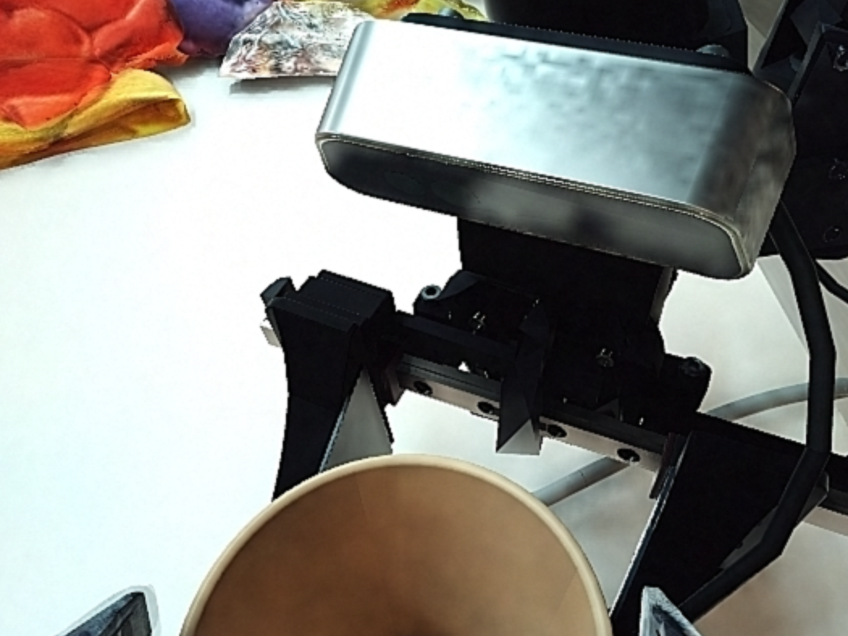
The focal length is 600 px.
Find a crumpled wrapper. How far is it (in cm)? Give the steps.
Position in the image: (280, 26)
Edge pixels: (294, 1), (298, 75)
Span in pixels = √((298 - 294)² + (75 - 1)²) = 74 px
Real span ≈ 6.0 cm
Distance = focal length · real span / span in pixels = 600 · 6.0 / 74 = 48.6 cm
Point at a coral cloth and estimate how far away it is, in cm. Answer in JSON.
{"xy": [41, 55], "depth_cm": 43.9}
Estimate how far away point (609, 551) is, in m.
0.23
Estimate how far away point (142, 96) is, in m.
0.42
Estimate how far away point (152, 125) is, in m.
0.44
